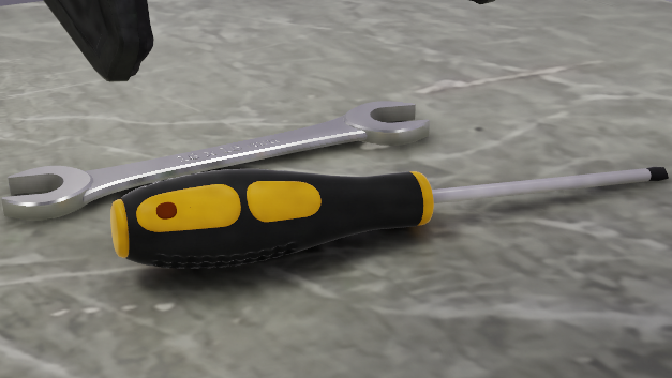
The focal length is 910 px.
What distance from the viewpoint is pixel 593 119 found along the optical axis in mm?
391

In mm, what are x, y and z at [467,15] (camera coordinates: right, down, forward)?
(79, -105, 548)

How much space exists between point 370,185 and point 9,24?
34.9cm

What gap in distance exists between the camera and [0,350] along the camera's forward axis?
0.796ft

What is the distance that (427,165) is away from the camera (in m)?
0.350

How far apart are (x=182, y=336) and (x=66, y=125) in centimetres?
17.6

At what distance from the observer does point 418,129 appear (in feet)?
1.206

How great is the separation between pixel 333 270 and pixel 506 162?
104mm

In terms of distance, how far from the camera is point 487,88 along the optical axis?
42.8cm

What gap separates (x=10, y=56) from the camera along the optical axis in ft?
1.596

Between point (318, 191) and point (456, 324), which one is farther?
point (318, 191)

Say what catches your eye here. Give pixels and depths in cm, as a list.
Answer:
- silver wrench (348,125): 37.2 cm

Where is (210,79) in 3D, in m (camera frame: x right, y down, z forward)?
(-0.062, -0.054, 0.445)

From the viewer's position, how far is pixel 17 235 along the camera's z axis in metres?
0.302

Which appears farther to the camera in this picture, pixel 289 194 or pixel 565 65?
pixel 565 65

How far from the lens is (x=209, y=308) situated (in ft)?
0.855

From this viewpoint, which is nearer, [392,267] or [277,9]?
[392,267]

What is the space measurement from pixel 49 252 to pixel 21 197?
0.032m
